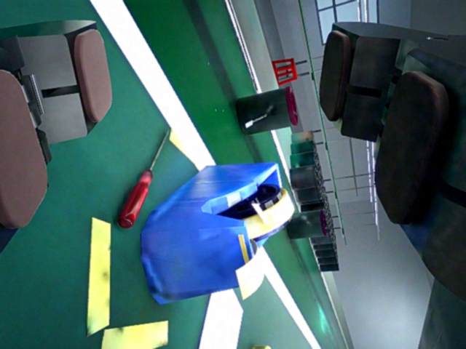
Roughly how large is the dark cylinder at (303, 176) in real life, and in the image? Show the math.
Actual size ≈ 8.9 cm
Edge pixels: (289, 179), (316, 175)
Apparent size = √((316 - 289)² + (179 - 175)²) = 27 px
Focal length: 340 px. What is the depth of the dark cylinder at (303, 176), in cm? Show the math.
Distance from the camera = focal length × actual size / apparent size = 340 × 8.9 / 27 = 112.1 cm
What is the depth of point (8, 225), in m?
0.066
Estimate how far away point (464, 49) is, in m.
0.073
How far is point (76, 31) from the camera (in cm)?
11.0
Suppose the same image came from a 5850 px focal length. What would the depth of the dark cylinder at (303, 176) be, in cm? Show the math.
Distance from the camera = focal length × actual size / apparent size = 5850 × 8.9 / 27 = 1928.3 cm
